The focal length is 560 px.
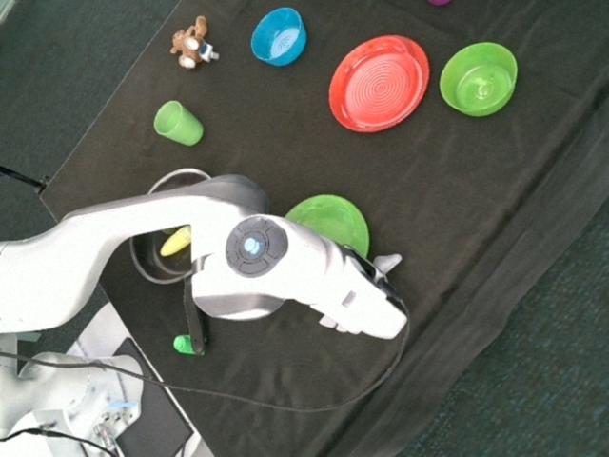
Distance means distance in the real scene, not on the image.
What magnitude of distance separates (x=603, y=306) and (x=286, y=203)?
0.748 meters

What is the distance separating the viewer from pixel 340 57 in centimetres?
106.6

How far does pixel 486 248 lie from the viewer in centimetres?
83.1

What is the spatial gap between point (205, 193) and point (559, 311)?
93.7 cm

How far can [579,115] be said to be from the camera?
81.1 centimetres

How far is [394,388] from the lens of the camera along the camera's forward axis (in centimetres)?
89.4

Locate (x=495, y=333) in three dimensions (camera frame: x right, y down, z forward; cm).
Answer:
(35.6, 19.6, 103.8)

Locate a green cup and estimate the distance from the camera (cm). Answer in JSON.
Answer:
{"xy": [167, 126], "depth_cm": 118.3}

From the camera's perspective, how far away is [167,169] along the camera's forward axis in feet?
4.000

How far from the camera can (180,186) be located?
1168 millimetres

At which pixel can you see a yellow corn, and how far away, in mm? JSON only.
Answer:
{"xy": [186, 235], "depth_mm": 1090}

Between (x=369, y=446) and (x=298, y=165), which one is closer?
(x=369, y=446)

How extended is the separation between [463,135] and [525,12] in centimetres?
22.4

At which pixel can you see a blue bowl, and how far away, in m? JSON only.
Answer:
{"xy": [280, 38], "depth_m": 1.156}

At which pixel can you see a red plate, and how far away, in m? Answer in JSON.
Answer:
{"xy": [396, 87], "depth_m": 0.979}

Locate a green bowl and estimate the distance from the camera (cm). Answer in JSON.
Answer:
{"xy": [481, 73], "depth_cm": 90.5}

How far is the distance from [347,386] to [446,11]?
0.659m

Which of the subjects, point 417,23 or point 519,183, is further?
point 417,23

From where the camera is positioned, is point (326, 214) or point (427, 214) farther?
point (326, 214)

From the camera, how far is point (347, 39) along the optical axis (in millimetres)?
1069

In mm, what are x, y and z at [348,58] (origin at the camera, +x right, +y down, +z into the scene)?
(82, -314, 1030)

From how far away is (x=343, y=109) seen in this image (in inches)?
40.22

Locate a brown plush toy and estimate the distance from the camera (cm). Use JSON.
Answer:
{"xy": [185, 43], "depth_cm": 118.6}
